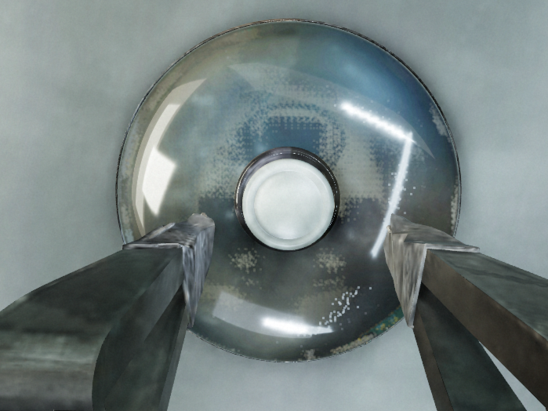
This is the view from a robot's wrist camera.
(1) Can you see whether point (291, 177) or point (103, 260) is farther from the camera?
Solution: point (291, 177)
(2) how much deeper in the frame is point (295, 149) than point (184, 331)
Roughly is fine.
Solution: roughly 3 centimetres
(3) Would you say point (119, 105) lies more than 30 centimetres from where the camera is?
Solution: no
(4) In this picture, how far from the camera is point (58, 70)? Roughly is fine.
Solution: roughly 17 centimetres
(5) Point (351, 334) is how far from the camera? Roughly is fine.
Solution: roughly 17 centimetres
(6) Tell me the distance between point (184, 331) and point (58, 70). Roughly is fine.
Solution: roughly 10 centimetres
(7) In three-dimensional space, how far apart are point (119, 105) and point (291, 177)? Roughly is fine.
Solution: roughly 7 centimetres
